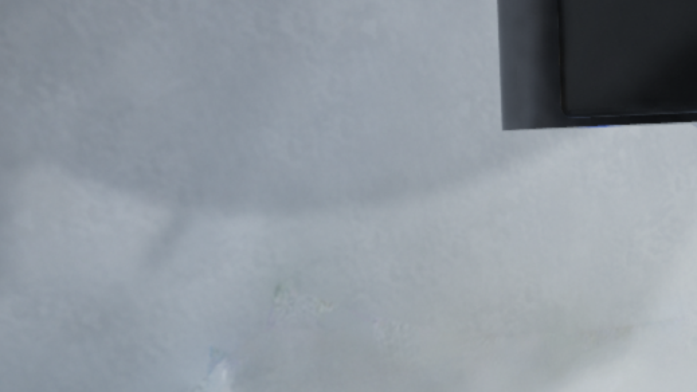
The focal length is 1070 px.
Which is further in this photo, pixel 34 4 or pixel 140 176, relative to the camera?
pixel 140 176

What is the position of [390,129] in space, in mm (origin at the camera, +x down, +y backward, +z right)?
(-69, -1107, 43)

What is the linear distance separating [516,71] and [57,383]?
0.975 m

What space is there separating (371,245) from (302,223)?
0.086 metres

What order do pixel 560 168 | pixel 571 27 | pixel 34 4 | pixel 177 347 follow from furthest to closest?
pixel 560 168 > pixel 177 347 > pixel 34 4 > pixel 571 27

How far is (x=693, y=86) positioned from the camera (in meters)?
0.111

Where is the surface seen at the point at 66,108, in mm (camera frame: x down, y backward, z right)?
(-78, -958, -249)

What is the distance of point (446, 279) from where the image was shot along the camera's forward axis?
119.3 centimetres

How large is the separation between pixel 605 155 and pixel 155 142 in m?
0.535

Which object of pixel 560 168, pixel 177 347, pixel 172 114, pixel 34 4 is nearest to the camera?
pixel 34 4

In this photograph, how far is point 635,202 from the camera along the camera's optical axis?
1283 mm

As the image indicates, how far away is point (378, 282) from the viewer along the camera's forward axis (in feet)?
3.788

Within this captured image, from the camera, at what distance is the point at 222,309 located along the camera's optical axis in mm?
1083

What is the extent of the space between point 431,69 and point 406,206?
0.149 meters

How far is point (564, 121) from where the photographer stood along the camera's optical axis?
117 mm

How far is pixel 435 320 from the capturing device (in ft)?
3.946

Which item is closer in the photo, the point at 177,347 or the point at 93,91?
the point at 93,91

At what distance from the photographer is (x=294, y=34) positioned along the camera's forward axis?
1.031 m

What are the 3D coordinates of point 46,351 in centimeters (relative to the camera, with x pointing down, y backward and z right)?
(14.5, -101.6, -28.2)

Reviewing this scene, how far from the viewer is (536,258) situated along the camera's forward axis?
1241 mm

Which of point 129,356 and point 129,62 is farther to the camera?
point 129,356

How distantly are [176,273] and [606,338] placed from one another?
57.0cm

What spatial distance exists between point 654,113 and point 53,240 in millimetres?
927
